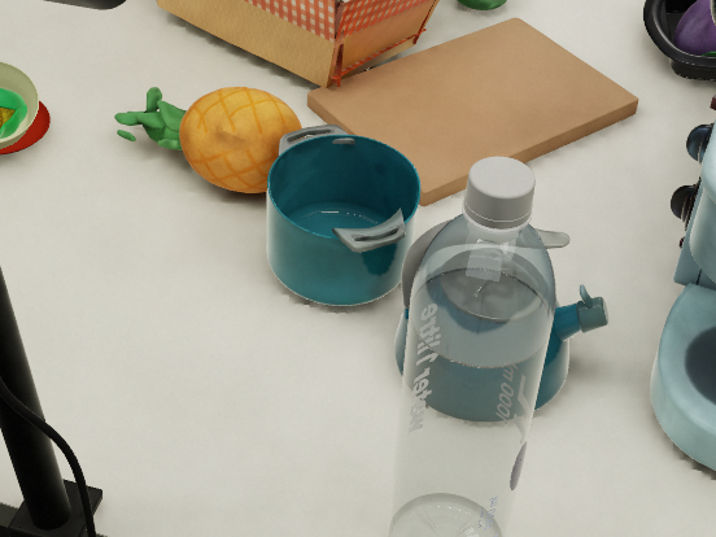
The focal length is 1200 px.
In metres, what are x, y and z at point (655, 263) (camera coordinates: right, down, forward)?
(0.237, -0.004, 0.954)

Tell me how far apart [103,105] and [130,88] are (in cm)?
3.5

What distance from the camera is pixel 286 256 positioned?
0.88 metres

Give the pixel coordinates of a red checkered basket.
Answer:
(389, 13)

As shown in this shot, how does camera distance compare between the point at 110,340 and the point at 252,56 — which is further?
the point at 252,56

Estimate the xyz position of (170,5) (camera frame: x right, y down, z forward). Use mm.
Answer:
(-183, -256, 1165)

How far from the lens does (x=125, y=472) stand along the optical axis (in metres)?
0.78

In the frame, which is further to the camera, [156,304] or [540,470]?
[156,304]

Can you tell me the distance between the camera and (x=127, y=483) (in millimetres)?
776

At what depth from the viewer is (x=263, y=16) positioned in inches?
42.56

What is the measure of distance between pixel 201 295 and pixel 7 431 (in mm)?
262

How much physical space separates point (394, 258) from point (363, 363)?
0.08m

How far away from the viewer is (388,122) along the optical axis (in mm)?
1050

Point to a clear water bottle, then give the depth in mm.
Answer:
[494, 304], 562 mm

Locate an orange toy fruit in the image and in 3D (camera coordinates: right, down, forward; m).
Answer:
(234, 127), at (-0.097, -0.111, 0.941)

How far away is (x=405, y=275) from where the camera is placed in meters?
0.82

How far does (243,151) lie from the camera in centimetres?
94.0

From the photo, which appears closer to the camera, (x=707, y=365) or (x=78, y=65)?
(x=707, y=365)

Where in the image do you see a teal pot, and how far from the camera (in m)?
(332,193), 0.964 m

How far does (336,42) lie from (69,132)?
24.7cm

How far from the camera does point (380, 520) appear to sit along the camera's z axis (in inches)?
30.03
